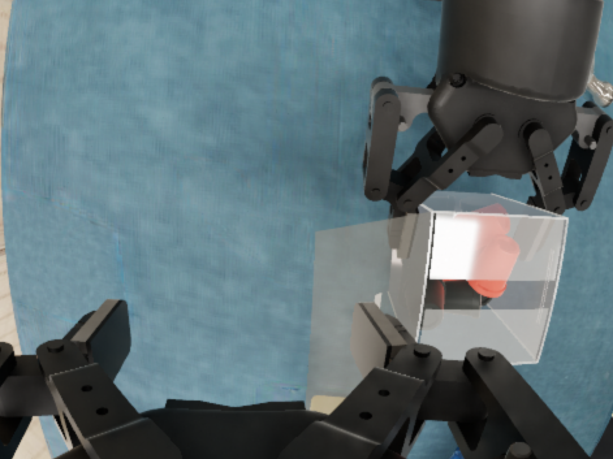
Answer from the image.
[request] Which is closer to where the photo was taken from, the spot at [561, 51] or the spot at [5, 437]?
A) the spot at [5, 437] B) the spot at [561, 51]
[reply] A)
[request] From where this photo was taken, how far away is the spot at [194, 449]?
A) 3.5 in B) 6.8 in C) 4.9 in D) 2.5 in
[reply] D)
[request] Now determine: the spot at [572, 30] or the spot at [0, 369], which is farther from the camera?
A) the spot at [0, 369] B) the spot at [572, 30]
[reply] B)
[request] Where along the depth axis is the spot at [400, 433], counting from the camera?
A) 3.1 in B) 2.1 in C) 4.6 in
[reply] A)
